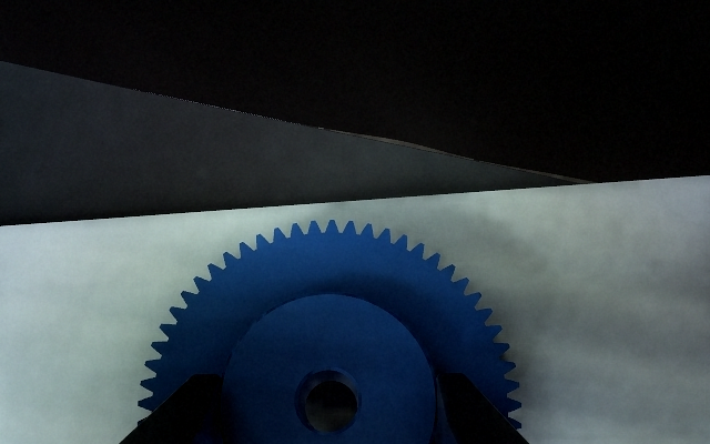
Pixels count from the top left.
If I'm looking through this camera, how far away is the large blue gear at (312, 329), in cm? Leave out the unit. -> 12.2
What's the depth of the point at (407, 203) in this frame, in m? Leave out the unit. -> 0.165
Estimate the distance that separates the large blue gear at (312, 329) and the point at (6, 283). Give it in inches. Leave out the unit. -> 2.9
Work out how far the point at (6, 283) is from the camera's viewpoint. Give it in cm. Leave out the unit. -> 16.0
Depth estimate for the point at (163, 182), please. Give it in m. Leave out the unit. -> 0.172
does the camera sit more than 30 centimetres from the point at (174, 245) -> No
